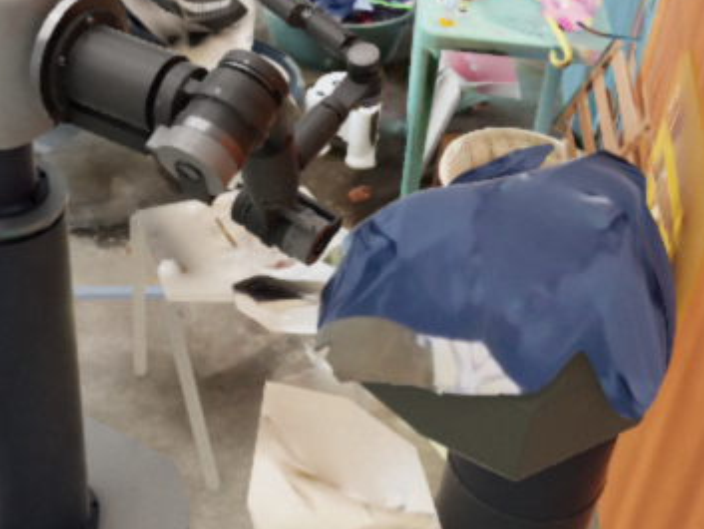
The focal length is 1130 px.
straight-line distance the navy jacket at (463, 304) to the surface at (639, 290):
0.9 feet.
Euclidean distance the wooden slatted chair at (629, 100) to the surface at (54, 100):
4.5 feet.
further back: the navy jacket at (463, 304) or the wooden slatted chair at (629, 100):
The wooden slatted chair.
the surface at (633, 274) depth estimate:
5.4 feet.
viewer distance to the surface at (429, 4):
8.8 feet.
the surface at (639, 290) or the surface at (54, 100) farther away:
The surface at (639, 290).
Euclidean the surface at (597, 328)–the surface at (633, 274):
0.4 feet.
the surface at (597, 328) depth from viewpoint:
5.3 feet.
